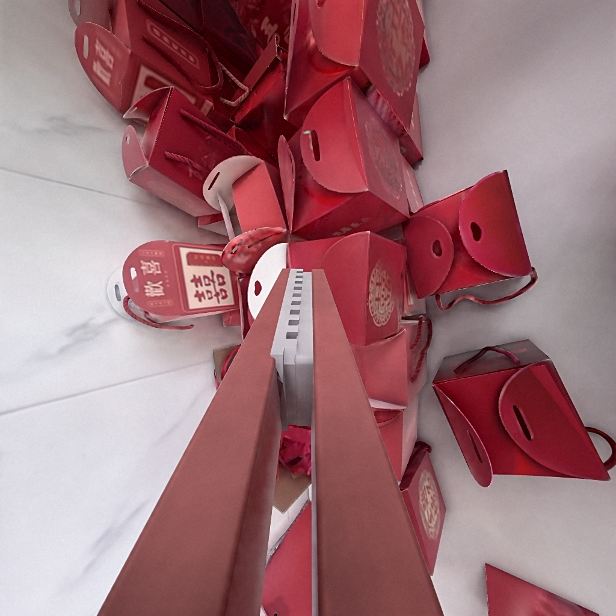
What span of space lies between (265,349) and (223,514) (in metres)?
0.02

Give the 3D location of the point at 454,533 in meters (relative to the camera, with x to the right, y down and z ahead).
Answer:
(0.204, 0.315, 0.297)

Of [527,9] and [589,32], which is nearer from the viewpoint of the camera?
[589,32]

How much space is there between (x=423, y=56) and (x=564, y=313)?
350mm

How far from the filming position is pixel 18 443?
21.7 centimetres

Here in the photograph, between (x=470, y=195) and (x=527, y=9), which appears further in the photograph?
(x=527, y=9)

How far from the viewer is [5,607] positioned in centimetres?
20.4

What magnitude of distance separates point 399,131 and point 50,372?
45.1 centimetres

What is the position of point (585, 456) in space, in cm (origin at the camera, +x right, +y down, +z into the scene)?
(20.9, 11.2, 16.0)

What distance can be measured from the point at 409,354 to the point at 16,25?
57.5 cm

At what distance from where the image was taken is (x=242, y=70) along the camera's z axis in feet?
1.13

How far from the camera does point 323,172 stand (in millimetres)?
164

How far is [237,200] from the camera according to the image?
239 millimetres

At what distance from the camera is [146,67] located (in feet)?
0.81

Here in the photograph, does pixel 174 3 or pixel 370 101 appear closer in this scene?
pixel 370 101

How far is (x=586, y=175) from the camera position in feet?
0.67

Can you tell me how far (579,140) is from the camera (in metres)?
0.20
